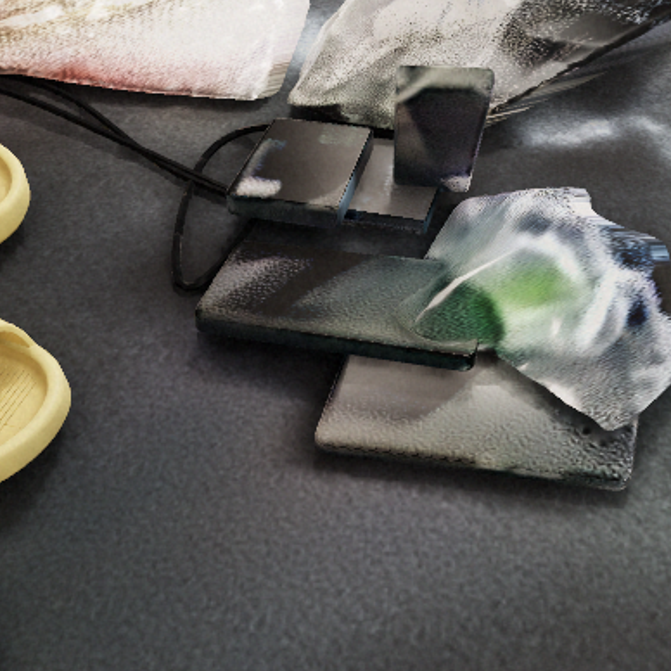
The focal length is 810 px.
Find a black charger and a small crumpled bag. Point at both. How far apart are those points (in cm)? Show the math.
Black charger: pixel (303, 180), depth: about 52.9 cm
Small crumpled bag: pixel (564, 258), depth: about 49.9 cm
Difference in the image plane: about 17.0 cm
Depth difference = 52.9 - 49.9 = 3.0 cm
Total distance = sqrt(difference in the image plane^2 + depth difference^2) = sqrt(17.0^2 + 3.0^2) = 17.3 cm
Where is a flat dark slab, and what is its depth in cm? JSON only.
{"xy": [334, 300], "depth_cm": 47.8}
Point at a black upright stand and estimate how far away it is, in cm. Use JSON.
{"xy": [452, 127], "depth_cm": 47.2}
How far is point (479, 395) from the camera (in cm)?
45.0
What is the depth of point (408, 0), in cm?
58.9
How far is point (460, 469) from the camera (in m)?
0.426
